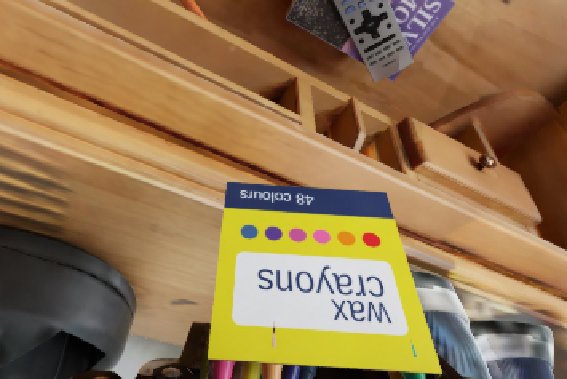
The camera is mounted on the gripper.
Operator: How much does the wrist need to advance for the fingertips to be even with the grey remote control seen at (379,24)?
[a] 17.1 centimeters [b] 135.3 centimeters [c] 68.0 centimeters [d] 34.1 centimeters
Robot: [d]
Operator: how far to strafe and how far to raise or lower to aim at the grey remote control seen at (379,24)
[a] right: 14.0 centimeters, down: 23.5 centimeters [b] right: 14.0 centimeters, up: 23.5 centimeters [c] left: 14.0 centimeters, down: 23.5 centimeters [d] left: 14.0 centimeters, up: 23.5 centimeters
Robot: [b]
